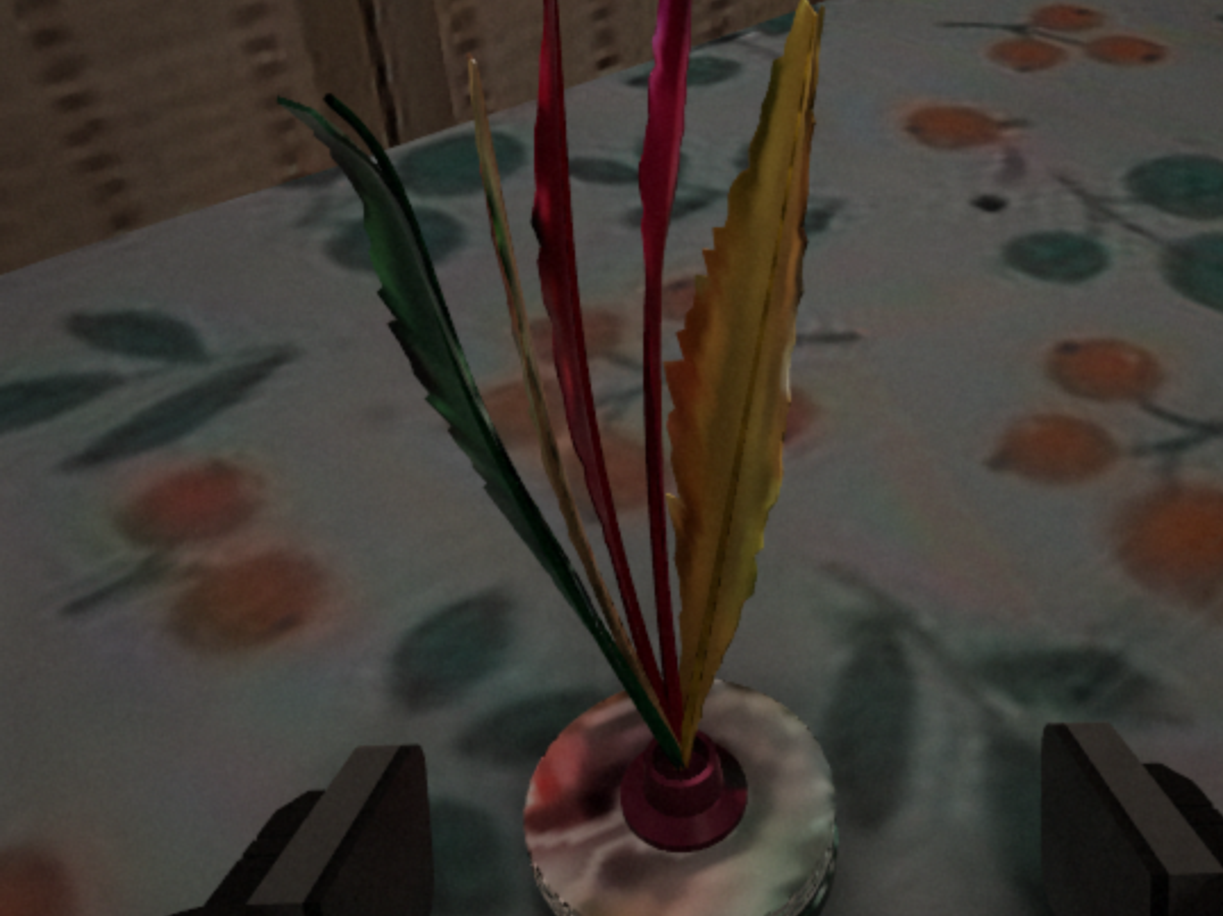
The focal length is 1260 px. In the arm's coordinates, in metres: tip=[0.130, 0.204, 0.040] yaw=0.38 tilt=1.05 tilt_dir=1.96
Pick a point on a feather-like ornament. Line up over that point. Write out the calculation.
Feather-like ornament: at (676, 835)
Where the gripper would land: (737, 853)
Error right in the image: about -0.008 m
Error up in the image: about 0.002 m
Image right, in the arm's axes = (cos(yaw), sin(yaw)) = (cos(0.38), sin(0.38)) = (0.929, 0.371)
Image up, in the arm's axes = (-sin(yaw), cos(yaw)) = (-0.371, 0.929)
Move = error right * image right + error up * image up = -0.008 * (0.929, 0.371) + 0.002 * (-0.371, 0.929) = (-0.008, -0.001) m
Target = tip + move = (0.130, 0.204) + (-0.008, -0.001) = (0.122, 0.203) m
Length of the move = sqrt((-0.008)^2 + (-0.001)^2) = 0.008 m
Lined up before moving (within 0.02 m)? 0.008 < 0.02, so yes
